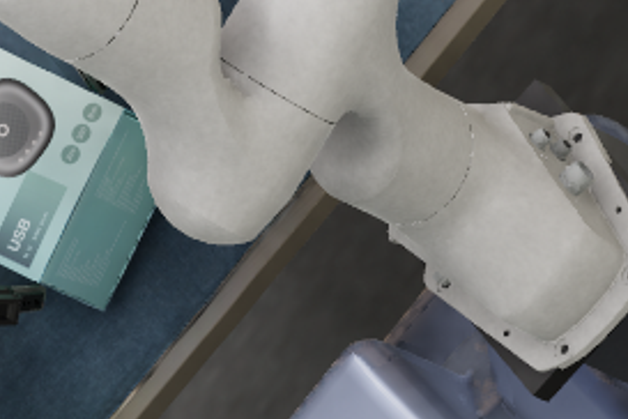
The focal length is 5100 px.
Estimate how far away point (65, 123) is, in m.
4.287
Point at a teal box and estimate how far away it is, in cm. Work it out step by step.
Location: (35, 146)
Opposite edges: (2, 264), (88, 92)
Size in the image = √((88 − 2)² + (264 − 92)²) = 192 px
True size ≈ 16.1 cm
Depth = focal length × true size ÷ size in the image = 5100 × 16.1 ÷ 192 = 427.7 cm
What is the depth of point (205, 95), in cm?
374.5
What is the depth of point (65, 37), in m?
3.674
